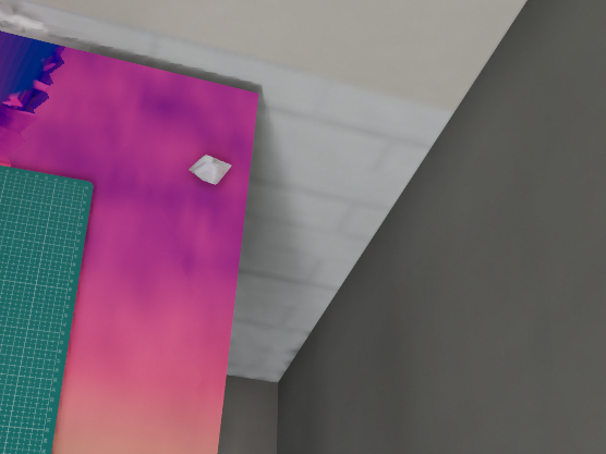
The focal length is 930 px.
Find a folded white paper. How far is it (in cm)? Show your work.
Position in the image: (215, 172)
Edges: (199, 158), (222, 177)
Size in pixels = √((222 - 199)² + (177 - 158)²) = 30 px
Actual size ≈ 3.4 cm
Distance from the camera = focal length · actual size / size in pixels = 930 · 3.4 / 30 = 105.4 cm
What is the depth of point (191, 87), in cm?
116.1
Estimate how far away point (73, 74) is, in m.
1.105
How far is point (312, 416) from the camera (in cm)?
159.9
